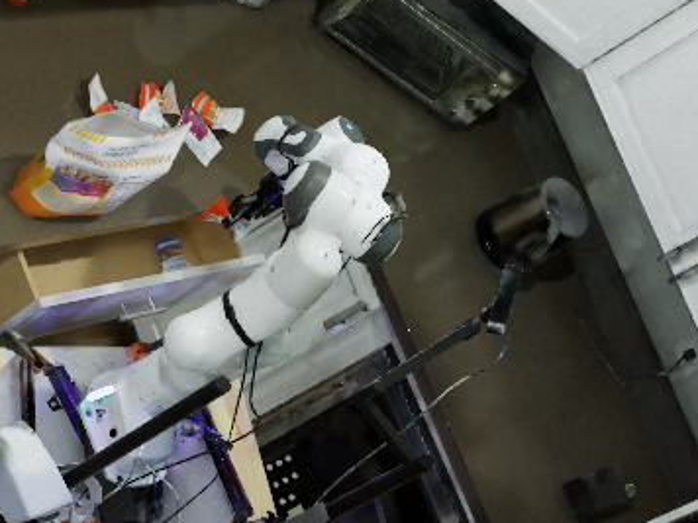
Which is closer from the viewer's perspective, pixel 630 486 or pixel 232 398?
pixel 232 398

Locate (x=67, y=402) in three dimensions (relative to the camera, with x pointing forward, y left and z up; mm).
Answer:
(4146, 510, -256)

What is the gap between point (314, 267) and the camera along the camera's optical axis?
148.05 inches

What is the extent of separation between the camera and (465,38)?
4.854m

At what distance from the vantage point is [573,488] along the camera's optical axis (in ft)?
15.920

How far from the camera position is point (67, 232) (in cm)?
425.0

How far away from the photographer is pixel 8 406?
13.359ft

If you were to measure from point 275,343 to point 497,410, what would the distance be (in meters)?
1.006

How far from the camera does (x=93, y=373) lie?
4.228 meters

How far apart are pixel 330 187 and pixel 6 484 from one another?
71.6 centimetres

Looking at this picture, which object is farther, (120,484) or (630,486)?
(630,486)

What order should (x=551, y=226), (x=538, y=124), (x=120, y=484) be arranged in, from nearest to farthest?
1. (x=120, y=484)
2. (x=551, y=226)
3. (x=538, y=124)

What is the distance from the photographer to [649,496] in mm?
5085

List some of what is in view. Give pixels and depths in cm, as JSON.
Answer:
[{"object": "headset", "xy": [34, 492], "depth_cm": 363.7}, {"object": "dark glossy cylinder", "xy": [548, 226], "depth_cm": 490.4}]

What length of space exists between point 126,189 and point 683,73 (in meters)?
1.208

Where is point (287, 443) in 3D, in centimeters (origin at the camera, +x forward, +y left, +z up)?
(511.2, 13.9, -41.1)

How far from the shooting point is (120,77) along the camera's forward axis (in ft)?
14.779

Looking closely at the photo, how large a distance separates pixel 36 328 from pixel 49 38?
0.568 metres
